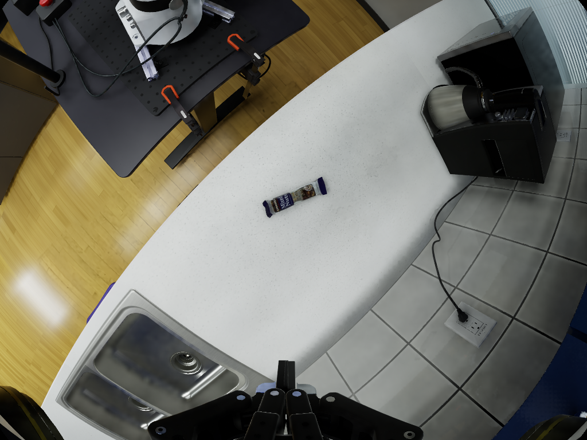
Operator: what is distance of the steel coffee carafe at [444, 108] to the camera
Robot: Close to 59.3 cm.
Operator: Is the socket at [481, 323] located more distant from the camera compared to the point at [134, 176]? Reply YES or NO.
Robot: NO
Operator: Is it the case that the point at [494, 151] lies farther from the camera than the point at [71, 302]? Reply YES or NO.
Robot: NO
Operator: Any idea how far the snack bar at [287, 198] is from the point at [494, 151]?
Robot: Somewhere around 59.1 cm.
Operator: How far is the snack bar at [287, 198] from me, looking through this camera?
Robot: The snack bar at [287, 198] sits about 58.0 cm away.
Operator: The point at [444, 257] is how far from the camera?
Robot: It's 66.7 cm away.
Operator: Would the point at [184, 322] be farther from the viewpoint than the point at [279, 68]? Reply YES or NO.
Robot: NO
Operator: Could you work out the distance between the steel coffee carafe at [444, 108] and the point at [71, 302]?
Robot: It's about 230.8 cm.
